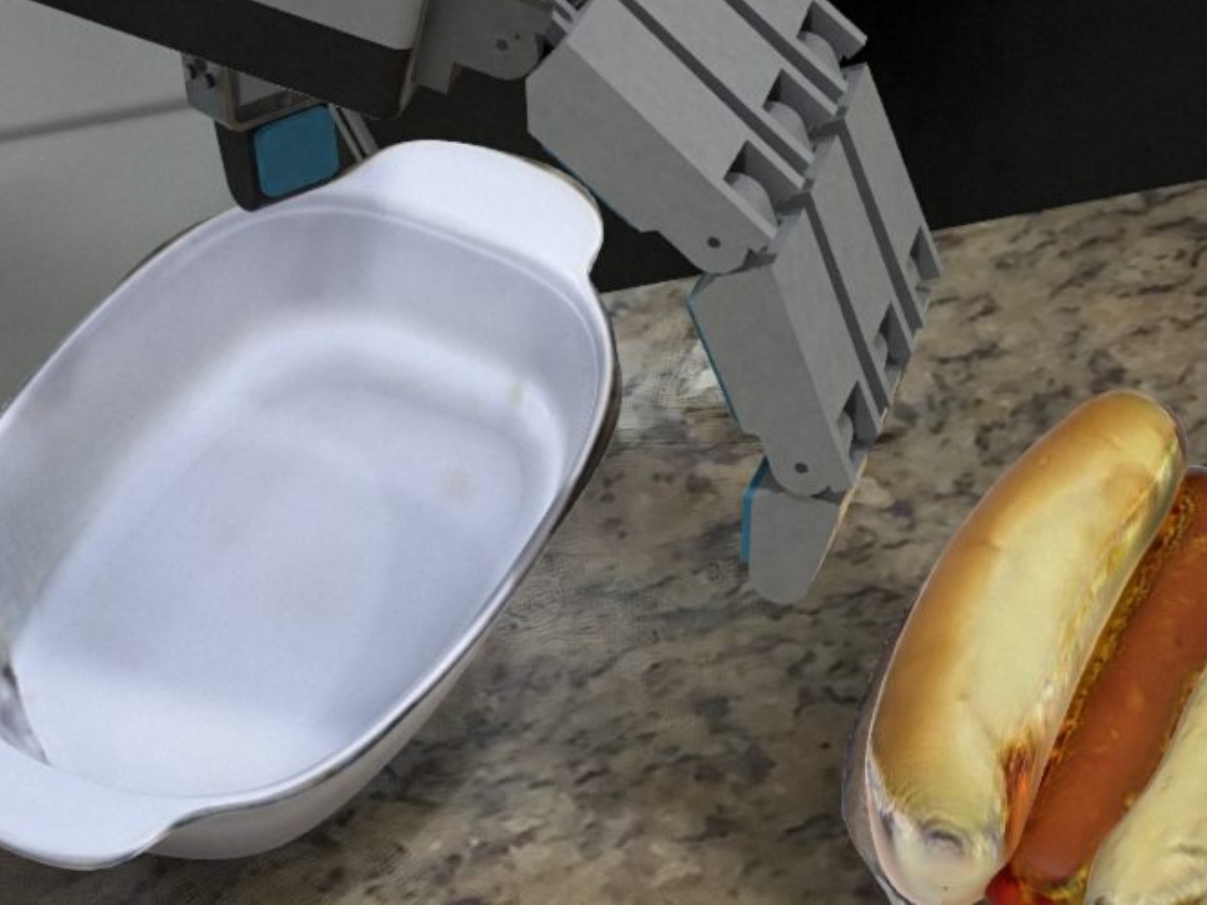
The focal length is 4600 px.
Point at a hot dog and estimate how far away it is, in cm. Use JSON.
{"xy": [960, 693], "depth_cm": 107.5}
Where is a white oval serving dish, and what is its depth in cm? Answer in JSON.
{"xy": [188, 498], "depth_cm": 121.3}
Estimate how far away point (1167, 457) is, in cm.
112.9
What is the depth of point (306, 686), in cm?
117.5
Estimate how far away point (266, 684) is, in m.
1.176
